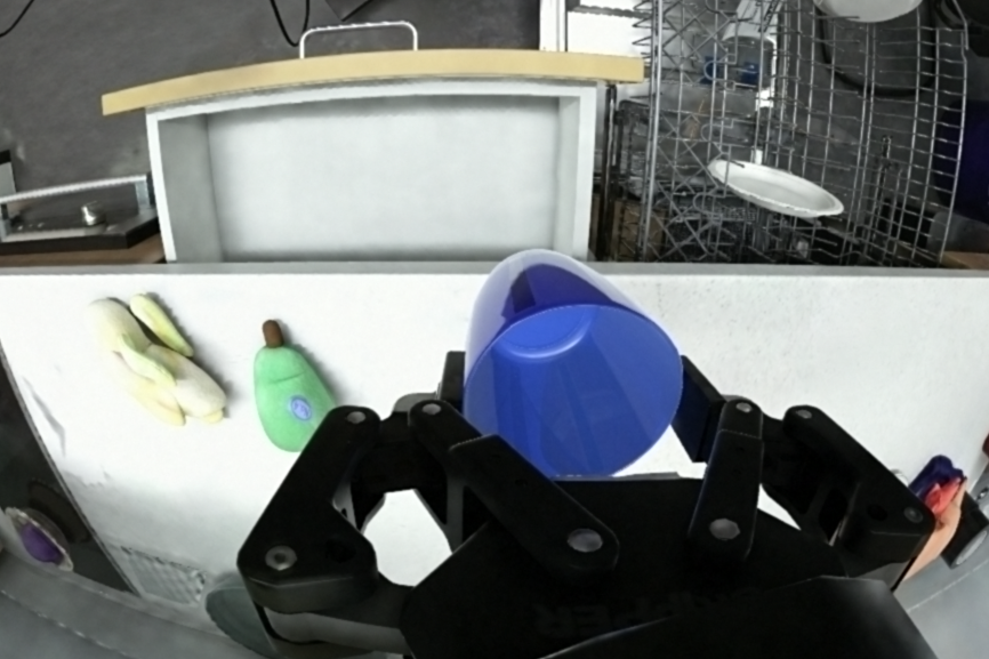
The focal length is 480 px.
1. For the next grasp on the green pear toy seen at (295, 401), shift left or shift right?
Left.
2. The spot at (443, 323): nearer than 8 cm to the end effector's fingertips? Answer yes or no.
No.
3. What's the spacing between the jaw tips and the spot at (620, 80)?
24.4 cm.
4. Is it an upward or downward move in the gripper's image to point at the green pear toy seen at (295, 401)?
Down.
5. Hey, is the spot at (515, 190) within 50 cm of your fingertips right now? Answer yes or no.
Yes.
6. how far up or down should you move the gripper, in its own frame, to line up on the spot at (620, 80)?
13.2 cm up.
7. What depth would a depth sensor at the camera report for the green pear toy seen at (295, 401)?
31.7 cm.
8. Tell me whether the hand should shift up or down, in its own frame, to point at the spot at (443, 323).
Down.
